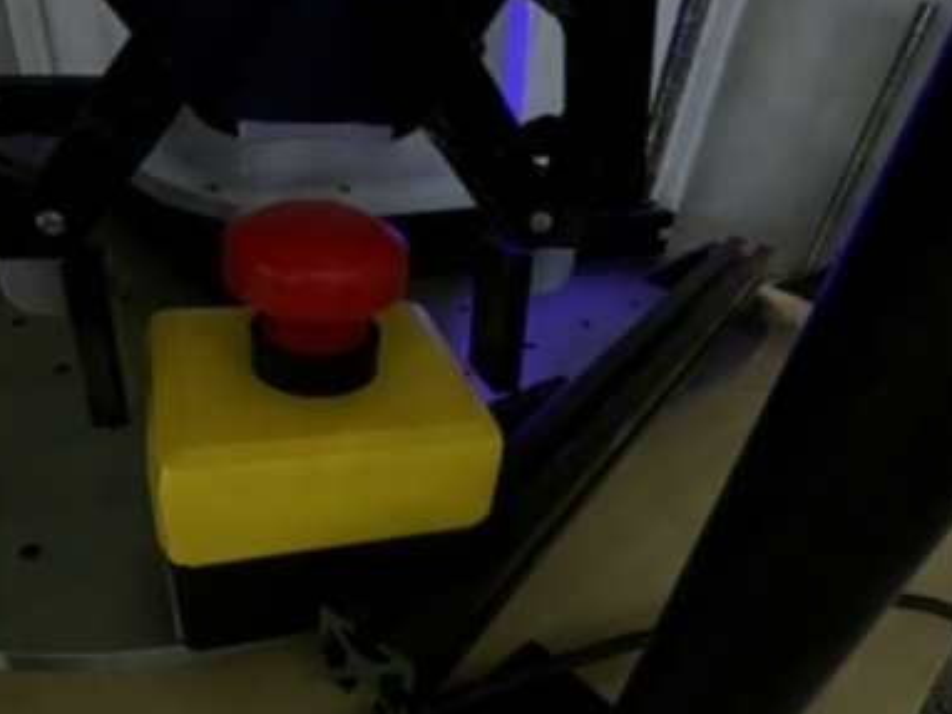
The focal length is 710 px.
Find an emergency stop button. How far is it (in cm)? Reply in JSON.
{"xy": [279, 459], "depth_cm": 13.9}
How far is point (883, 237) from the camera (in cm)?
6.8
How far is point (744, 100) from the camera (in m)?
1.029
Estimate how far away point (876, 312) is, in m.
0.069
